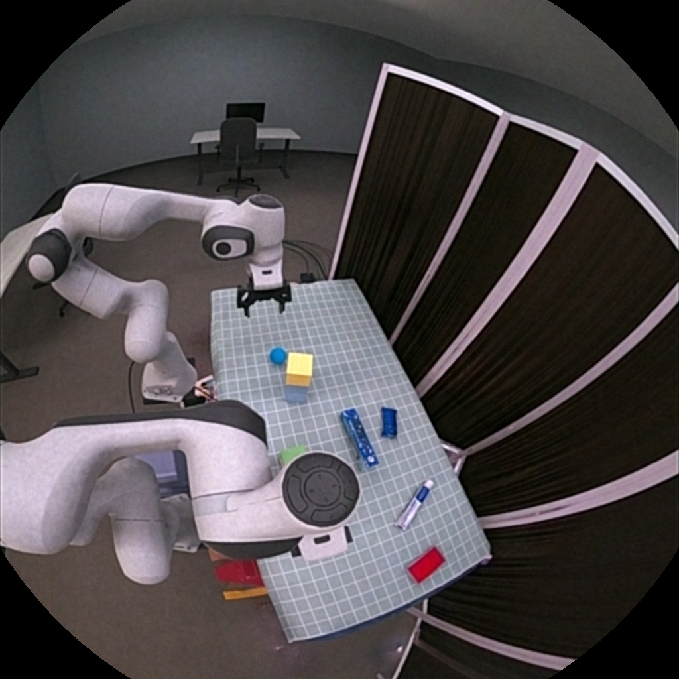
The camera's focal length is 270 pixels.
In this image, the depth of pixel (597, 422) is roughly 59.4 cm.
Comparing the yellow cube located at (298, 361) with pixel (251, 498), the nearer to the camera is pixel (251, 498).
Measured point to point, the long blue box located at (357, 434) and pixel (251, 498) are 67.8 cm apart.
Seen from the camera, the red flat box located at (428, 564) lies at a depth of 63.5 cm.
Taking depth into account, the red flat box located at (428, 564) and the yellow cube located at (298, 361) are 78.5 cm apart.
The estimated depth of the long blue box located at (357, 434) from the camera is 84.9 cm.
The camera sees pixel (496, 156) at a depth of 78.3 cm.
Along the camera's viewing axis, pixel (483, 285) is 85.7 cm out.
